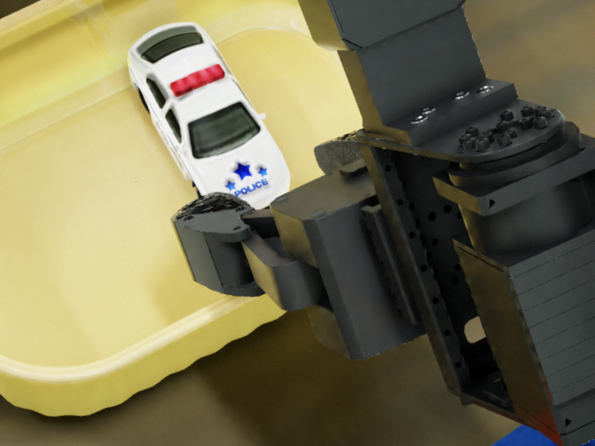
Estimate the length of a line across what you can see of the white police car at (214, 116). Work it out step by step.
True span ≈ 4.2 cm
Edge pixels: (165, 145), (247, 98)
Apparent span = sqrt((247 - 165)^2 + (145 - 98)^2) = 95 px
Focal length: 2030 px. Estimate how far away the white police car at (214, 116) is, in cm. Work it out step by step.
Depth = focal length * true span / apparent span = 2030 * 4.2 / 95 = 89.7 cm
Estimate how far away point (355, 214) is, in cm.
68.6
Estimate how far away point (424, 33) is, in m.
0.64
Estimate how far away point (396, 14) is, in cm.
63.5
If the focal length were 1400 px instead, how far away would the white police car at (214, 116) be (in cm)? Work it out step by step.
Depth = focal length * true span / apparent span = 1400 * 4.2 / 95 = 61.9 cm
